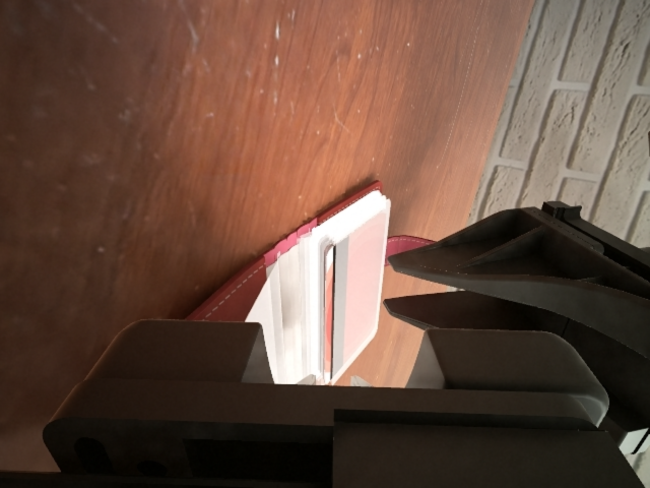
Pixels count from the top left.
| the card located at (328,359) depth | 19.5cm |
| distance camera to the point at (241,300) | 13.1cm |
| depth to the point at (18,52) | 6.5cm |
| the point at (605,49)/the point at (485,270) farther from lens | the point at (605,49) |
